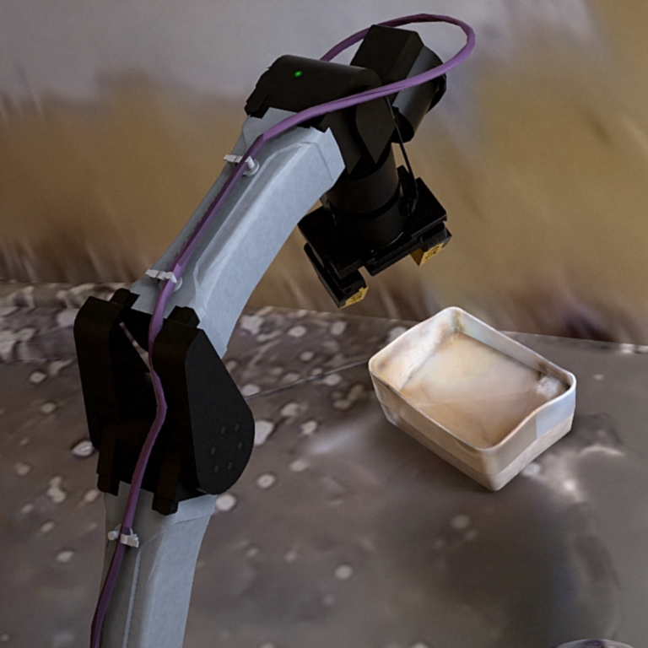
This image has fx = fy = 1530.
The long thin grey stick near x=316, y=375 and the cream rectangular tub near x=511, y=415 sit about 230 mm from each other.
The additional distance from the camera to the cream rectangular tub near x=511, y=415, beyond point x=375, y=110, is 320 mm.
Measured from the camera, the farther of the long thin grey stick near x=316, y=375 and point x=114, y=616 is the long thin grey stick near x=316, y=375.
From the lens, point x=393, y=402 is about 1401 mm away.
The distance between the lens and point x=137, y=643 is 1003 mm.
In this image, the depth of point x=90, y=436 is roughly 1008 mm.
Point x=499, y=466 is more remote from the camera than point x=129, y=623 by 328 mm.
